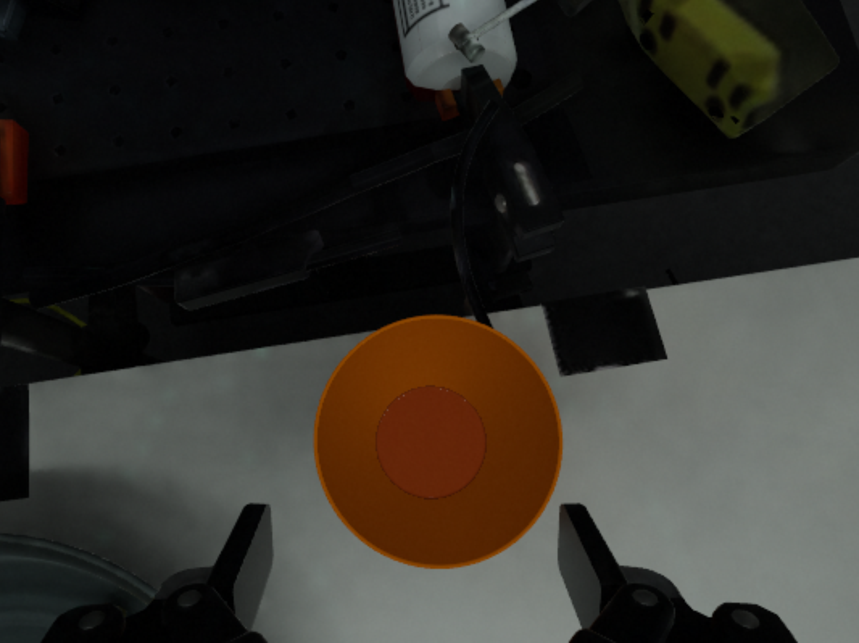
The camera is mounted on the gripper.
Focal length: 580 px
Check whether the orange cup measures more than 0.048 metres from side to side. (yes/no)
Yes
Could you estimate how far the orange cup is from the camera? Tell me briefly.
The depth is 0.258 metres.
